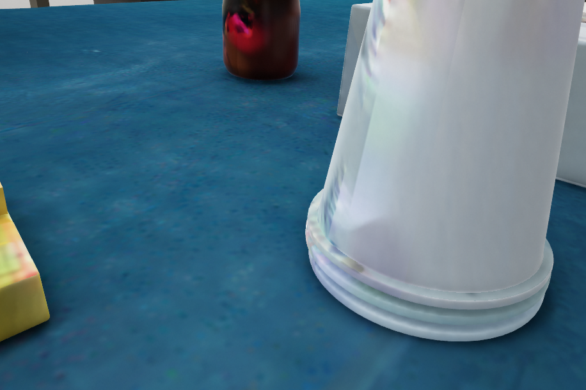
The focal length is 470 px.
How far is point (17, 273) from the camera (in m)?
0.108
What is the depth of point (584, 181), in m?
0.209
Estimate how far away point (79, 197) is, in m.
0.168
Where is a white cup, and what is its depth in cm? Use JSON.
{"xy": [389, 217], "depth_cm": 11.6}
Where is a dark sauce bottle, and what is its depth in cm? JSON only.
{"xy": [266, 41], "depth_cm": 30.9}
